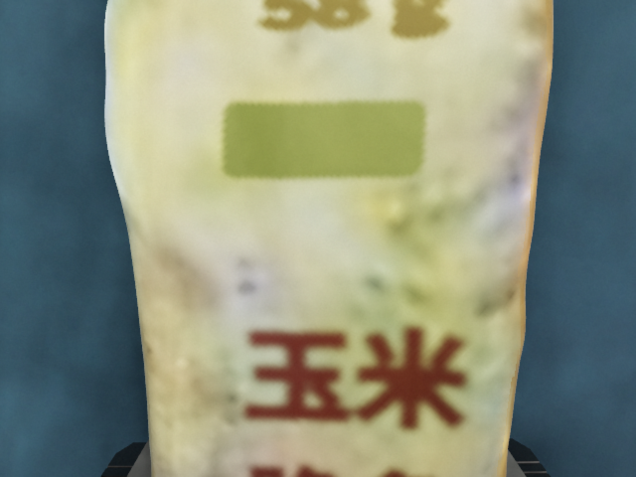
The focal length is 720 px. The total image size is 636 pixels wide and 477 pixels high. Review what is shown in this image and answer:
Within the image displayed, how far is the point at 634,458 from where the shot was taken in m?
0.159

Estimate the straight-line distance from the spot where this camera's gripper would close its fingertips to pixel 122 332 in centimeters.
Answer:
5.1

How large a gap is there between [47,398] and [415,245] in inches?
4.17

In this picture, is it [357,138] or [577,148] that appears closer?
[357,138]

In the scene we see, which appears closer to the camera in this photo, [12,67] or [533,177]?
[533,177]

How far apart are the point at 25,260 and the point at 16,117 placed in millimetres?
30

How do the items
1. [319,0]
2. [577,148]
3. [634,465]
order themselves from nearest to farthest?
1. [319,0]
2. [577,148]
3. [634,465]

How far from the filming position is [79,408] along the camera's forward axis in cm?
16.2

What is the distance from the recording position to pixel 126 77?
9.2 cm

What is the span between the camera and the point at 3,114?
0.469ft

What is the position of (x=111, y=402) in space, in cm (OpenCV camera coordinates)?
(-4.6, 3.7, 16.1)

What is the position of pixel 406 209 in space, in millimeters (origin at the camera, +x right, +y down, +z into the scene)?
(11, -4, 92)

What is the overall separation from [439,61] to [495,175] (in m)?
0.016

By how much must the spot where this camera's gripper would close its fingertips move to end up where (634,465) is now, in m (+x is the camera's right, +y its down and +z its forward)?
(0.069, 0.003, 0.013)

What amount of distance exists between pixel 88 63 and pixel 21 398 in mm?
77

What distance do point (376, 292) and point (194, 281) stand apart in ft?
0.080

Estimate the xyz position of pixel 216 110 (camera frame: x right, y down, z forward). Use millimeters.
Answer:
(-13, -16, 91)

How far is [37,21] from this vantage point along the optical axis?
0.137 m

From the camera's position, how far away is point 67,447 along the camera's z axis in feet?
0.543

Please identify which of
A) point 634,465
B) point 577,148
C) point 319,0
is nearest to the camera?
point 319,0

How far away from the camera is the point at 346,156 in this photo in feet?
0.299

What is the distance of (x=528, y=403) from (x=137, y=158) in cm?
10.3

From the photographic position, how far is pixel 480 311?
0.314 ft

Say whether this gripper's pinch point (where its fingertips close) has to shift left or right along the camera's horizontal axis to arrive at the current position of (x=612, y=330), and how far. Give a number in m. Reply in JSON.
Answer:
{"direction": "right", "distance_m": 0.060}

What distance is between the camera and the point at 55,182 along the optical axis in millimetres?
147

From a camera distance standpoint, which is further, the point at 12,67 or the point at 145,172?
the point at 12,67
